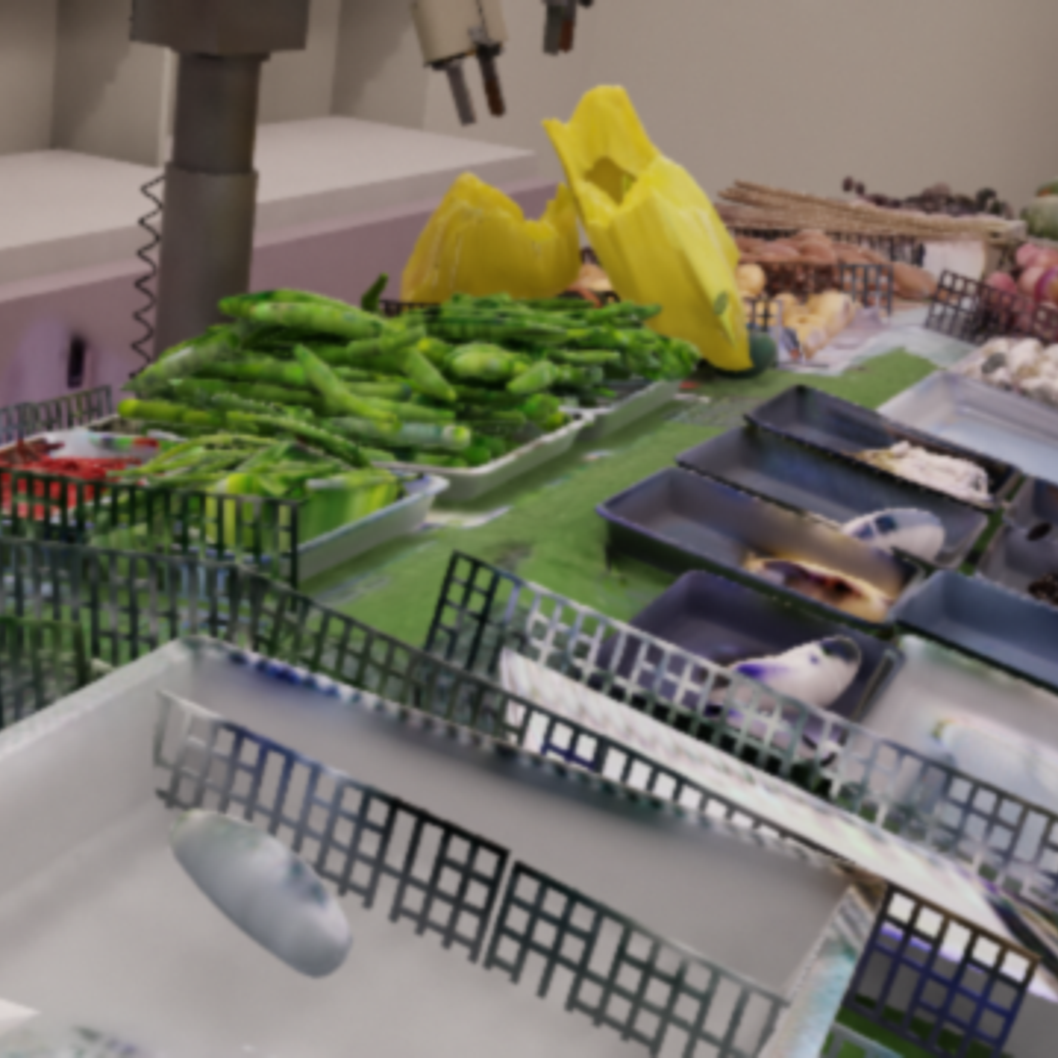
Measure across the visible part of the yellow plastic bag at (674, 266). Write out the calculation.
Physical span ≈ 50.1 cm
Edges: (578, 105), (736, 369)
Apparent span = √((736 − 578)² + (369 − 105)²) = 308 px
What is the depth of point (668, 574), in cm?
218.5
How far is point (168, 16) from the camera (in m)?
3.15
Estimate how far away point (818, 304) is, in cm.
340.7
